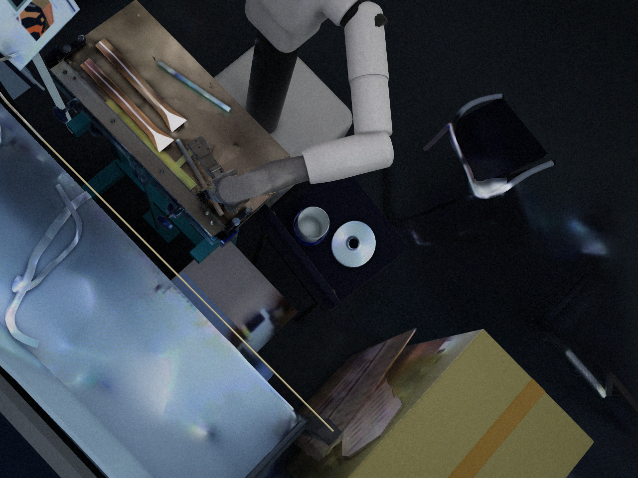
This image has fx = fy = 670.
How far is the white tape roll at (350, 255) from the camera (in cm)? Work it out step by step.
Actual size ≈ 15.7 cm
Edges: (337, 260), (370, 228)
Size in pixels = √((370 − 337)² + (260 − 228)²) = 46 px
Distance = focal length × actual size ÷ size in pixels = 670 × 15.7 ÷ 46 = 228.7 cm
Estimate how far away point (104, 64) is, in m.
1.80
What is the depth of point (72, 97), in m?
1.80
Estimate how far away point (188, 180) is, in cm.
176.9
